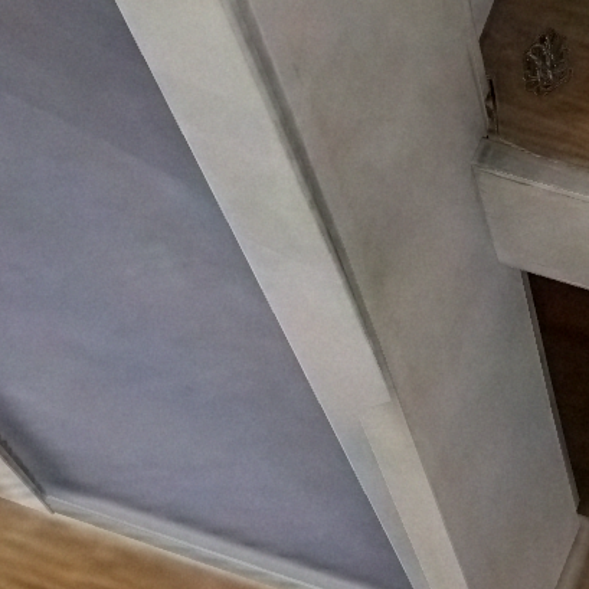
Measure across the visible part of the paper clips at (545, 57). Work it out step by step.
True size ≈ 3.3 cm
Endpoints: (541, 33), (551, 92)
Size in pixels = √((551 - 541)² + (92 - 33)²) = 60 px
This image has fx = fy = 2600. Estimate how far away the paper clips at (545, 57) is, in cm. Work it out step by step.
Depth = focal length · true size / size in pixels = 2600 · 3.3 / 60 = 143.0 cm
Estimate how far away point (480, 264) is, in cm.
148.4
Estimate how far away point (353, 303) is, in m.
1.285
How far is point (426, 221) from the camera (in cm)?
134.7
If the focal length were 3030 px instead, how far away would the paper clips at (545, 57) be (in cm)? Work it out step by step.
Depth = focal length · true size / size in pixels = 3030 · 3.3 / 60 = 166.7 cm
